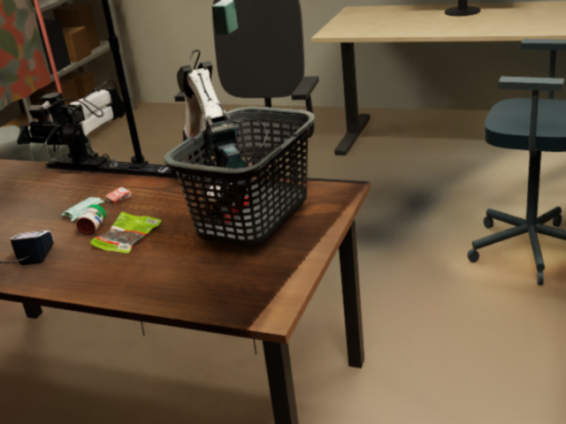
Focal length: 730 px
Q1. What is the true 3D distance from the green packet seen at x=126, y=238 to the barcode scanner seen at x=35, y=242 (feet)?
A1. Just about 0.8 ft.

Q2. How far off is the grey plastic basket seen at x=237, y=232 from the jar seen at x=96, y=218 (feet)?
A2. It comes to 1.6 ft.

Q3. Can you estimate how far point x=239, y=299 is from point x=313, y=77 (feet)?
A3. That's roughly 6.2 ft.

Q4. In this image, is the jar seen at x=96, y=218 over 4 ft away from the camera? Answer yes or no.
A4. Yes.

